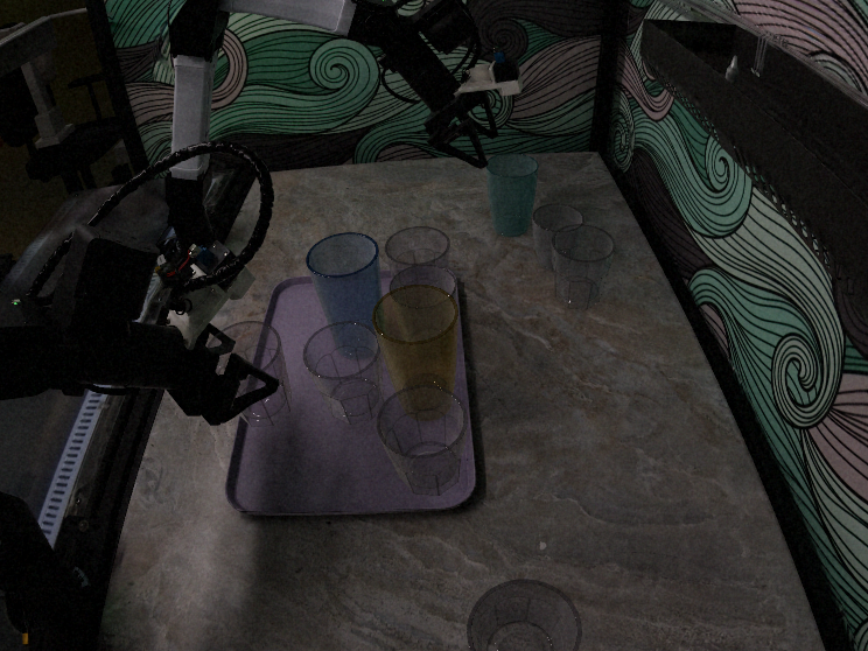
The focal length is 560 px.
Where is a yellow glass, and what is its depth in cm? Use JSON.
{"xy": [401, 324], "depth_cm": 58.1}
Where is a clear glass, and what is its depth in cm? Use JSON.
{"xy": [349, 348], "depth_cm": 60.8}
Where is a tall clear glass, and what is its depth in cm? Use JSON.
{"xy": [579, 273], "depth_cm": 69.3}
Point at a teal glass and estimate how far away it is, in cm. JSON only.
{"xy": [506, 173], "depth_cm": 87.0}
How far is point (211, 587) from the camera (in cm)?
43.3
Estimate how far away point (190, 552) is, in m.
0.459
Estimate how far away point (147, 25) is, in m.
0.865
